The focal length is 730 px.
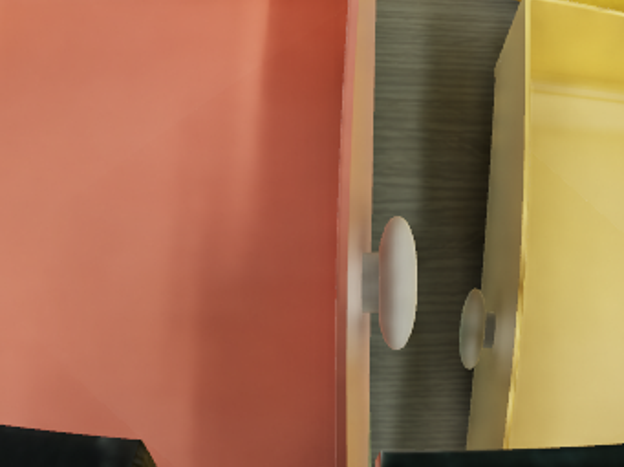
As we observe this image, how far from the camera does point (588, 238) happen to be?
240mm

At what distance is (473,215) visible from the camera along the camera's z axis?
0.818ft

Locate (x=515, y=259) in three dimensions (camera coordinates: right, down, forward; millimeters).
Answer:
(53, 7, 186)

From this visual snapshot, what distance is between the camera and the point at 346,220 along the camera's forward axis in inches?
3.87

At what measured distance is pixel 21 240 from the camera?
0.559ft

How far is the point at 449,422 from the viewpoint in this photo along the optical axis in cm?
24.2

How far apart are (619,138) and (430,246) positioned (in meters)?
0.079

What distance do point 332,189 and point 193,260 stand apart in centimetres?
3.6

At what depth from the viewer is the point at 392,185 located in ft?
0.833

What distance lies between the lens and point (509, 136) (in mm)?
206

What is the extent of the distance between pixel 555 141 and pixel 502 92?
34mm

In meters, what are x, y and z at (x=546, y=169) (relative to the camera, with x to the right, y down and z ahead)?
(0.082, -0.022, 0.245)

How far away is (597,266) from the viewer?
0.239 metres

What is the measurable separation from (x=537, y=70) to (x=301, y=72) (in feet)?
0.348

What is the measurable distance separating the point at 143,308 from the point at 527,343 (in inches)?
5.32

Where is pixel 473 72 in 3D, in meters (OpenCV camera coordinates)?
(0.058, -0.058, 0.256)

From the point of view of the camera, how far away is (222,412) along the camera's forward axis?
0.160m
